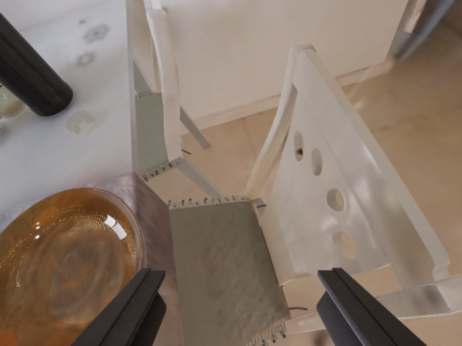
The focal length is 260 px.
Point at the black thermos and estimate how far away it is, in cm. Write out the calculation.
Position in the image: (18, 57)
Endpoints: (4, 87), (38, 54)
Apparent span = sqrt((38 - 4)^2 + (87 - 54)^2) = 47 px
True span ≈ 10.3 cm
Distance from the camera = focal length * true span / apparent span = 260 * 10.3 / 47 = 57.0 cm
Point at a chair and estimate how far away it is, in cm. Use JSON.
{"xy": [158, 121], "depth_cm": 100.6}
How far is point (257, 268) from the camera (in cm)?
68.9
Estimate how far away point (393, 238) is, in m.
0.264
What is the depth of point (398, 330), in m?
0.087
